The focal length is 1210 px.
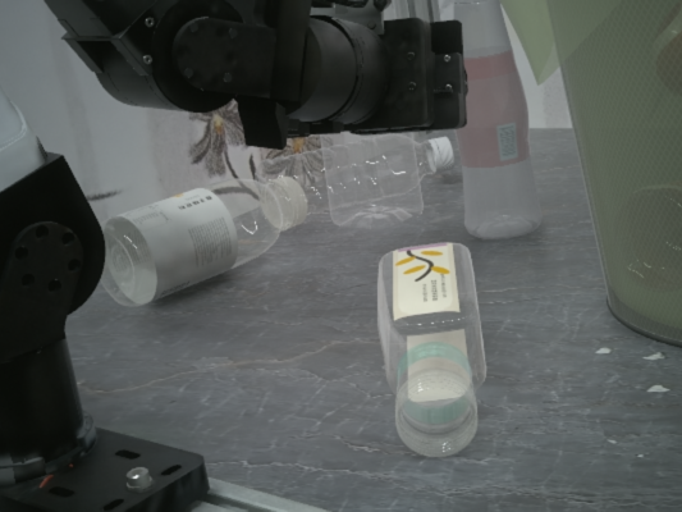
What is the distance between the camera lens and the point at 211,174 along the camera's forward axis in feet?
3.729

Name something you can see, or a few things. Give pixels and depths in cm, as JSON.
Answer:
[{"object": "clear plastic bottle", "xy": [421, 328], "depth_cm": 61.7}, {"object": "drink container", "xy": [238, 210], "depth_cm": 90.8}]

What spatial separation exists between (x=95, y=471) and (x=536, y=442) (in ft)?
0.695

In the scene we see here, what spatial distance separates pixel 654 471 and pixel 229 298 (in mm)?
402

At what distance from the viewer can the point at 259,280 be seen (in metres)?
0.898

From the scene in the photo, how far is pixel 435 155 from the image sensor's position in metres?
1.054

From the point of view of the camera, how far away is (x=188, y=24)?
589 millimetres

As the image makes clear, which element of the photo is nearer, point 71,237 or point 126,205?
point 71,237

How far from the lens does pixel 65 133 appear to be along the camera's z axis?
39.82 inches

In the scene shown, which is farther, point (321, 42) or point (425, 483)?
point (321, 42)

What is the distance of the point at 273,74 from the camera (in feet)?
2.113

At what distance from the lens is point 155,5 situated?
1.913 feet

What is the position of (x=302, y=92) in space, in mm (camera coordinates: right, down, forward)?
(-20, -87, 644)

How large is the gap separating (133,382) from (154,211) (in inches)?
6.86

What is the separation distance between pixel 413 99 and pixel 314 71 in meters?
0.106

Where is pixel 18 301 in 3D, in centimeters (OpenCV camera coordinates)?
(-14.8, 2.1, 55.6)

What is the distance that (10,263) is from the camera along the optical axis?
551mm

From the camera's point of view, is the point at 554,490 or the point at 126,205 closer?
the point at 554,490
